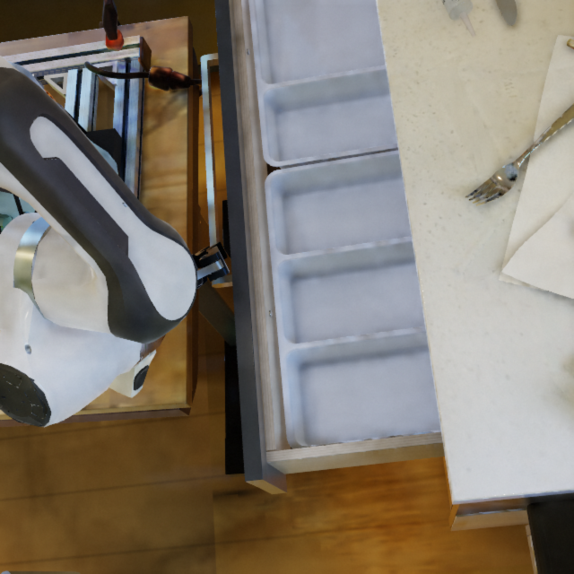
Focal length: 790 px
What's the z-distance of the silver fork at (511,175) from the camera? I'd estimate 0.84 metres.
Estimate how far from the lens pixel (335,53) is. 1.12 metres from the camera.
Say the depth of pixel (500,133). Estimated at 0.86 metres.
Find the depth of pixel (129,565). Roughly 1.68 metres.
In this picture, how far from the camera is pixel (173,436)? Approximately 1.76 metres.
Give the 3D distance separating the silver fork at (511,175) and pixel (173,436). I'd say 1.14 metres.
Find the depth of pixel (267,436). Looks like 0.87 metres.
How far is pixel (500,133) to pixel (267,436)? 0.42 metres
